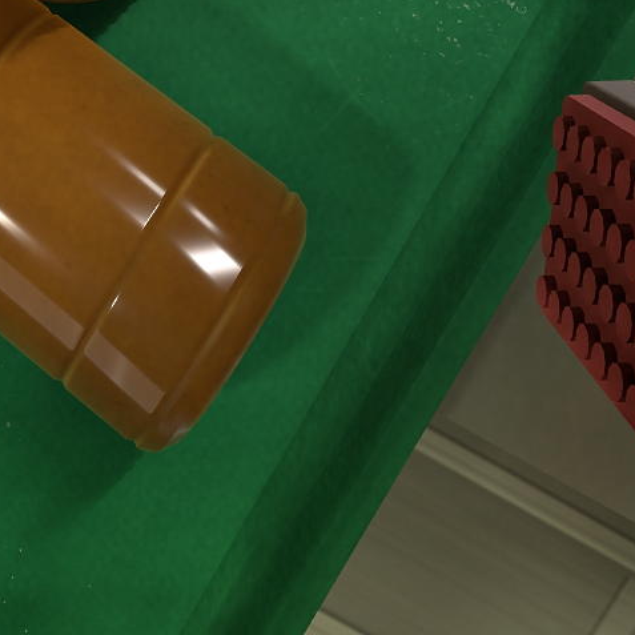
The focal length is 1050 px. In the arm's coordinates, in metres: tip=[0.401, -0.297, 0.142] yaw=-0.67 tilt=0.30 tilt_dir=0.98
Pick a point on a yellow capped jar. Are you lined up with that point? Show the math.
Yellow capped jar: at (60, 197)
Spot straight below the gripper: (205, 201)
Error right in the picture ≈ -0.027 m
Error up in the picture ≈ 0.002 m
Picture right, in the arm's axes = (cos(yaw), sin(yaw)) = (cos(-0.67), sin(-0.67)) = (0.784, -0.621)
Picture up, in the arm's axes = (-sin(yaw), cos(yaw)) = (0.621, 0.784)
Move = error right * picture right + error up * picture up = -0.027 * (0.784, -0.621) + 0.002 * (0.621, 0.784) = (-0.020, 0.018) m
New position = tip + move = (0.401, -0.297) + (-0.020, 0.018) = (0.381, -0.279) m
Length of the move = sqrt((-0.020)^2 + 0.018^2) = 0.027 m
Lined up (within 0.02 m)? 0.027 >= 0.02, so no
